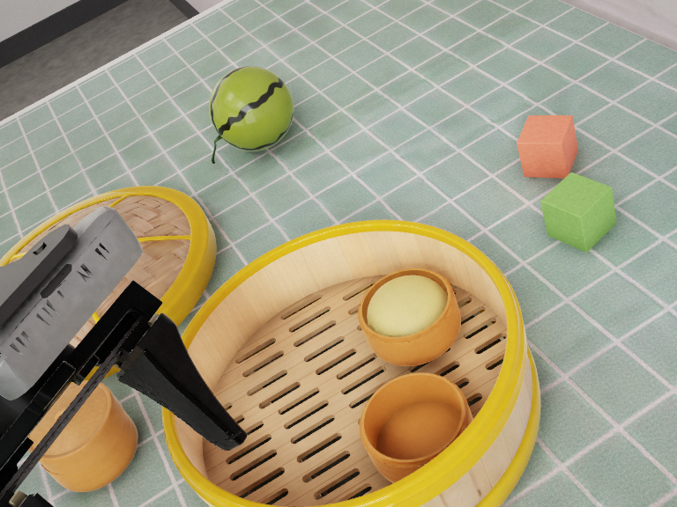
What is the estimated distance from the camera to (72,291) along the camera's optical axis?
33.5 centimetres

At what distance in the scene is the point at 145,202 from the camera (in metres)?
0.74

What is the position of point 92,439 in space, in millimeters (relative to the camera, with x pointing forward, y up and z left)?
(533, -117, 154)

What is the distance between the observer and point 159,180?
80.8 centimetres

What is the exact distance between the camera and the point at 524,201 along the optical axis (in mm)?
630

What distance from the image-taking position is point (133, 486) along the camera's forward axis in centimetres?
55.3

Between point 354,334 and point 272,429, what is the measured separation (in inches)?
3.30

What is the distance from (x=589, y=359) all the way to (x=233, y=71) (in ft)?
1.35

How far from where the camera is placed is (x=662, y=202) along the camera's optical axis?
0.59 m

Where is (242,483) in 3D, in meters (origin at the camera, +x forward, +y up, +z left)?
(0.504, -0.136, 0.057)

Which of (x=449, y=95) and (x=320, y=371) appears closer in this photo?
(x=320, y=371)

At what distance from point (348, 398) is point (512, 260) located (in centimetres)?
15.6

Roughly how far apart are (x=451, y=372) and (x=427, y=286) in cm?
5.5

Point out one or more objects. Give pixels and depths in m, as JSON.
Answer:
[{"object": "small orange-brown round container", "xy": [419, 353], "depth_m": 0.514}, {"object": "green striped watermelon", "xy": [268, 114], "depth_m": 0.741}, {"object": "green block", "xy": [577, 195], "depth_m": 0.567}, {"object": "orange-red block", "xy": [542, 134], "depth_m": 0.625}]

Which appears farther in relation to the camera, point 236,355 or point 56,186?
point 56,186

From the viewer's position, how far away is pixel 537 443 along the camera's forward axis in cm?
48.4

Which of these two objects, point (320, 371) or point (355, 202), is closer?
point (320, 371)

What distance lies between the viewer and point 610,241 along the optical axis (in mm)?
575
